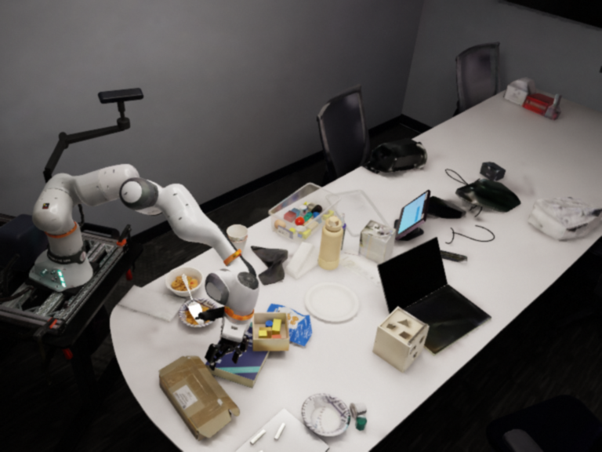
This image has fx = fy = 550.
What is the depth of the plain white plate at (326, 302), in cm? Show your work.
Real size ≈ 22.2 cm
Opposite edges: (305, 296), (358, 307)
Size in the image = √((358 - 305)² + (307 - 296)²) = 54 px
Depth = focal length · real size / size in the image = 550 · 22.2 / 54 = 226.1 cm
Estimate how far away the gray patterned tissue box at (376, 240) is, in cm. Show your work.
Real size ≈ 16.9 cm
Opposite edges: (369, 259), (383, 224)
Size in the image = √((383 - 369)² + (259 - 224)²) = 38 px
Depth = focal length · real size / size in the image = 550 · 16.9 / 38 = 244.6 cm
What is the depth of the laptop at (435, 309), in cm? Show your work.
Real size ≈ 40.0 cm
Opposite edges: (398, 255), (457, 341)
Size in the image = √((457 - 398)² + (341 - 255)²) = 104 px
Depth = focal length · real size / size in the image = 550 · 40.0 / 104 = 211.5 cm
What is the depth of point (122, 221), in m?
3.392
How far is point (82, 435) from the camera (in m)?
2.473
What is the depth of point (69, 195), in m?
1.853
